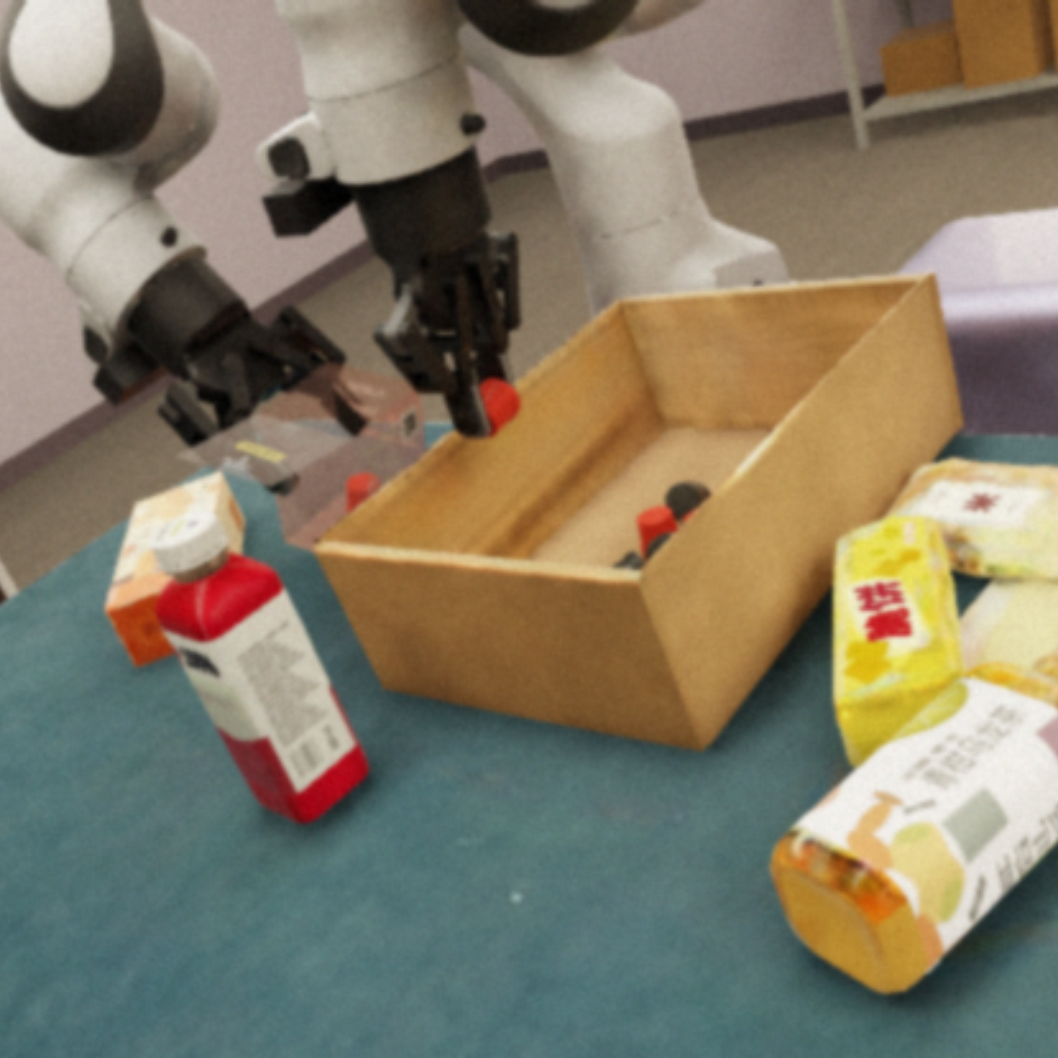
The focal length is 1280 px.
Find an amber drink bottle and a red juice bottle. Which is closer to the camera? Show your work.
Amber drink bottle: pixel (865, 903), depth ≈ 48.6 cm
Red juice bottle: pixel (198, 609), depth ≈ 67.9 cm
Comparison: 48.6 < 67.9
Closer: amber drink bottle
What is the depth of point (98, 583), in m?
1.19
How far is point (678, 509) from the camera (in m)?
0.86
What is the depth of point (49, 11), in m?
0.75
